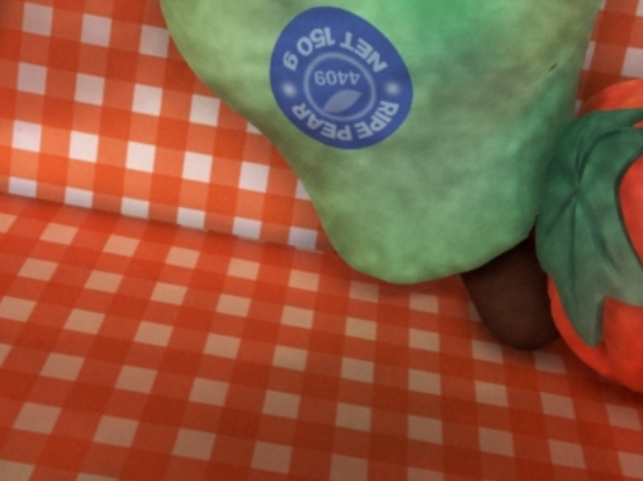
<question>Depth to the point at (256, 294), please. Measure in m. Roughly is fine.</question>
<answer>The camera is 0.19 m from the point at (256, 294).</answer>
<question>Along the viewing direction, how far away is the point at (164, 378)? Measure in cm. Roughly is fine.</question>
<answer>The camera is 16 cm from the point at (164, 378).</answer>
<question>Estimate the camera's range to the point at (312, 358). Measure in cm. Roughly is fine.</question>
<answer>Around 17 cm.</answer>
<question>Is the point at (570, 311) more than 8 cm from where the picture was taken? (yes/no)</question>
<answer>yes</answer>
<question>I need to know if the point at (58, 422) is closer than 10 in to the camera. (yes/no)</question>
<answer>yes</answer>
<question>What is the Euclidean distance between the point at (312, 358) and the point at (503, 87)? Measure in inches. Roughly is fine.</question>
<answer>roughly 2 in</answer>
